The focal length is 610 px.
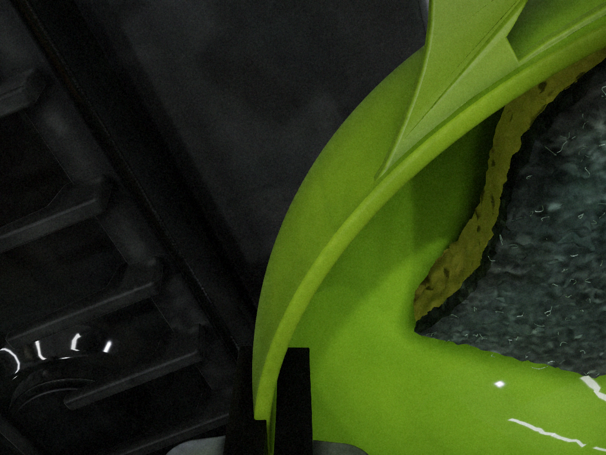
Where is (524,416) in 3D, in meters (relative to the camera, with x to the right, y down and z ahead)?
(0.080, 0.068, 0.220)

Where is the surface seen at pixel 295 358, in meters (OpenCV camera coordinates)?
(-0.002, 0.029, 0.135)

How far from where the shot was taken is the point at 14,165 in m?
0.35

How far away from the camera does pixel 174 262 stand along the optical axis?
34.4cm

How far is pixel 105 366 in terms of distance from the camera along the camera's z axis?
0.42m

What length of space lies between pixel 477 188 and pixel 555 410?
0.298 feet

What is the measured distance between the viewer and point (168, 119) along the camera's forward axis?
38.2cm

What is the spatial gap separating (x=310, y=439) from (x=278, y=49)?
296 mm

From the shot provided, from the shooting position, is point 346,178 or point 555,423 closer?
point 346,178

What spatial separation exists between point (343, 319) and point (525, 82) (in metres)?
0.12

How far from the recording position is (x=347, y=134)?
11.7 cm

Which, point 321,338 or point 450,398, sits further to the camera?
point 450,398

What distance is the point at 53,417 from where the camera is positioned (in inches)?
16.24

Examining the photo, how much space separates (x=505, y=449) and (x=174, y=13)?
0.28 m

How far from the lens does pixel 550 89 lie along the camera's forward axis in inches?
5.56

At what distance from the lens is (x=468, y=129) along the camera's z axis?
9.0 centimetres

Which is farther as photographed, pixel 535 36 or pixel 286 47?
pixel 286 47
